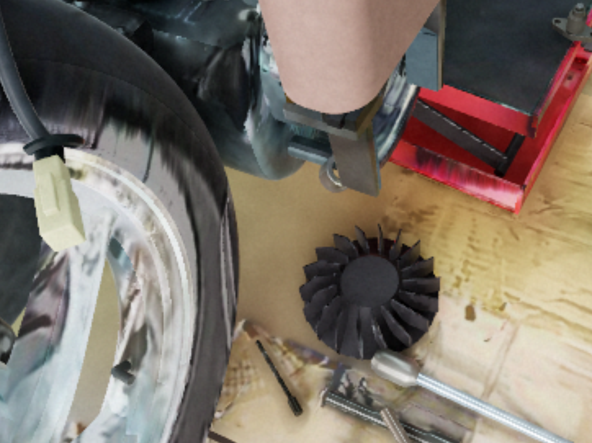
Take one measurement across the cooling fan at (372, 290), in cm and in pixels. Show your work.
Real span ≈ 12.7 cm
Opposite edges: (304, 305), (437, 276)
Span in pixels = √((437 - 304)² + (305 - 276)²) = 136 px
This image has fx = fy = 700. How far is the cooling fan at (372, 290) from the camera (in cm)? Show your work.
Distance = focal length × real span / span in pixels = 700 × 12.7 / 136 = 65.4 cm
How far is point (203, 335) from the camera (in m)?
0.50
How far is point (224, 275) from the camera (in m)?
0.49
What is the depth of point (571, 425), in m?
0.57
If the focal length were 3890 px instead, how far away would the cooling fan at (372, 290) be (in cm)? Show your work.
Distance = focal length × real span / span in pixels = 3890 × 12.7 / 136 = 363.3 cm
